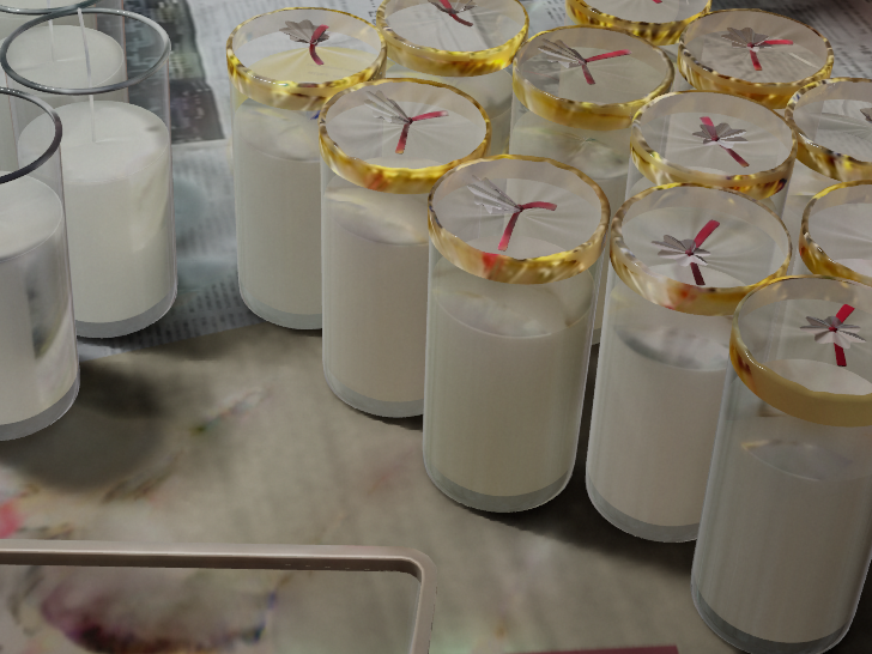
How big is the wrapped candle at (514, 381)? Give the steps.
Physical span ≈ 16.7 cm
Edges: (512, 511), (520, 154)
Apparent span = √((520 - 512)² + (511 - 154)²) = 357 px
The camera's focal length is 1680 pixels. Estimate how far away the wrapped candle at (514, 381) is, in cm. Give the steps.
Distance = focal length · physical span / apparent span = 1680 · 16.7 / 357 = 78.6 cm
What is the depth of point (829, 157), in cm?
78.0
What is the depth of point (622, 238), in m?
0.714
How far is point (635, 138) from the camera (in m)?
0.777
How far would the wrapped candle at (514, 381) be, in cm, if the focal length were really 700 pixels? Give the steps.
Distance = focal length · physical span / apparent span = 700 · 16.7 / 357 = 32.7 cm
